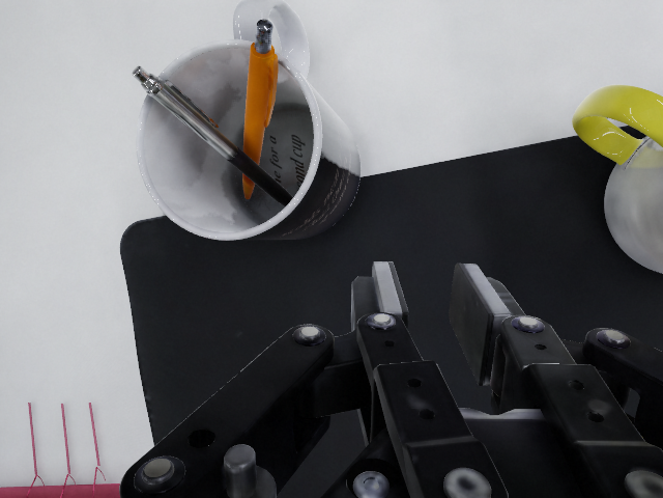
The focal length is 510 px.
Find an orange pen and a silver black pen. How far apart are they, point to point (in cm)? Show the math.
Orange pen: pixel (254, 123), depth ~ 24.5 cm
Silver black pen: pixel (174, 98), depth ~ 22.9 cm
Gap in the image plane ~ 3.4 cm
Depth gap = 24.5 - 22.9 = 1.6 cm
Total distance = sqrt(gap in the image plane**2 + depth gap**2) = sqrt(3.4**2 + 1.6**2) = 3.8 cm
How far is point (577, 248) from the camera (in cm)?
28.9
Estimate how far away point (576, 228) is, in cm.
28.9
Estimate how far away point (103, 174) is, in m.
0.36
